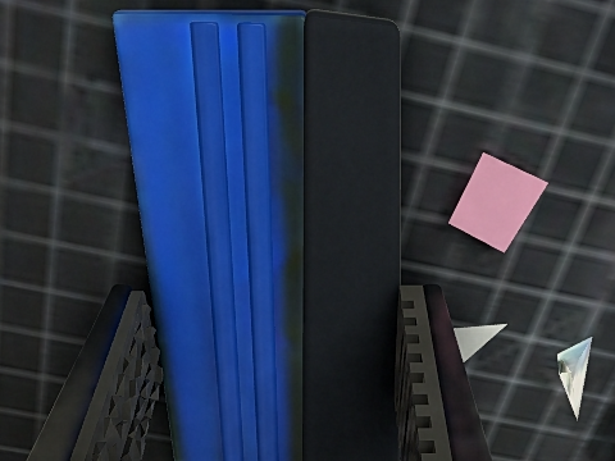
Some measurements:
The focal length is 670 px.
Checking: how far is the pink paper square at (x=497, y=185) from my camera right now, in meters? Format: JSON

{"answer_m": 0.112}

Give me the range from the camera to the surface at (x=196, y=249). Give it in meters. Format: JSON

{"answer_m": 0.115}

Between the surface at (x=525, y=26) and the surface at (x=190, y=395), which is at greater depth? Format: JSON

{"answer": "surface at (x=190, y=395)"}

what is distance of the surface at (x=317, y=310) to the camera
Give it in meters. Format: JSON

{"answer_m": 0.116}

Compute the norm of the vector from the pink paper square at (x=497, y=185) to the surface at (x=446, y=238). Give it in meters. Format: JSON

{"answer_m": 0.014}

Which one's further back, the surface at (x=540, y=425) or the surface at (x=123, y=438)? Format: JSON

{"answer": "surface at (x=540, y=425)"}

